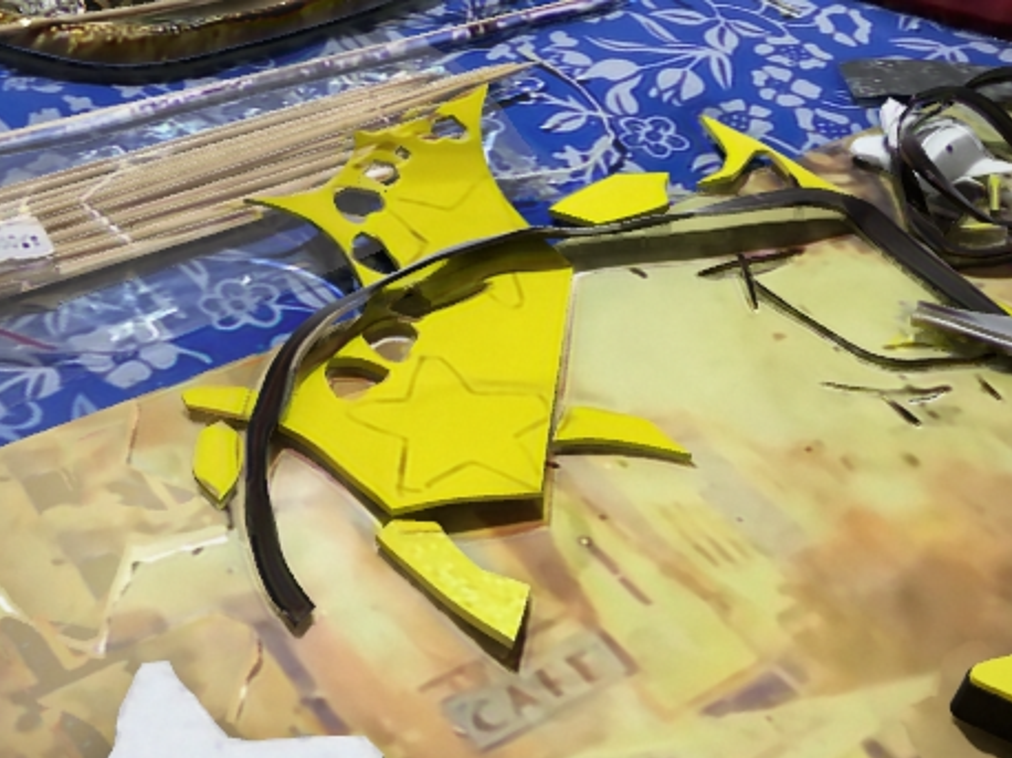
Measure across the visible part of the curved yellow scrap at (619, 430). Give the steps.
True span ≈ 2.7 cm
Endpoints: (557, 424), (669, 435)
Apparent span = √((669 − 557)² + (435 − 424)²) = 113 px
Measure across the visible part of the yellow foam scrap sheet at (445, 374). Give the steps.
True span ≈ 6.0 cm
Endpoints: (309, 354), (554, 390)
Apparent span = √((554 − 309)² + (390 − 354)²) = 248 px
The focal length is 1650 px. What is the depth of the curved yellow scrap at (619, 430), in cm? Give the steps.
Depth = focal length × true span / apparent span = 1650 × 2.7 / 113 = 39.4 cm
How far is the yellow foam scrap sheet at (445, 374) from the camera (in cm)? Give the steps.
Depth = focal length × true span / apparent span = 1650 × 6.0 / 248 = 39.9 cm
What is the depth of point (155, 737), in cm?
31.6
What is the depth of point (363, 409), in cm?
39.2
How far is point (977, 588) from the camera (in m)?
0.374
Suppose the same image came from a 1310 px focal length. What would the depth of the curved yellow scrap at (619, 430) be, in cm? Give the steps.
Depth = focal length × true span / apparent span = 1310 × 2.7 / 113 = 31.3 cm
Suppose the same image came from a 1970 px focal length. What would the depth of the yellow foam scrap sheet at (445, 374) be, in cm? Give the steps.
Depth = focal length × true span / apparent span = 1970 × 6.0 / 248 = 47.7 cm
